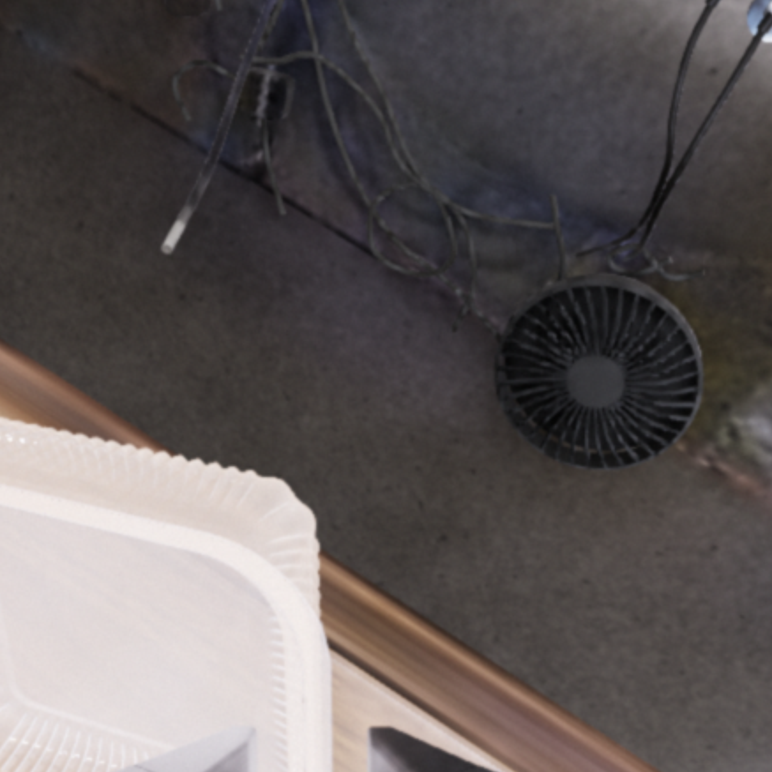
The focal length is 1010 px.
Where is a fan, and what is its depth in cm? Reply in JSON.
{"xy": [628, 357], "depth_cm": 100.3}
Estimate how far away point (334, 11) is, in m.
1.051
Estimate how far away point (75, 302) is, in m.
1.327
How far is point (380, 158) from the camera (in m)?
1.099
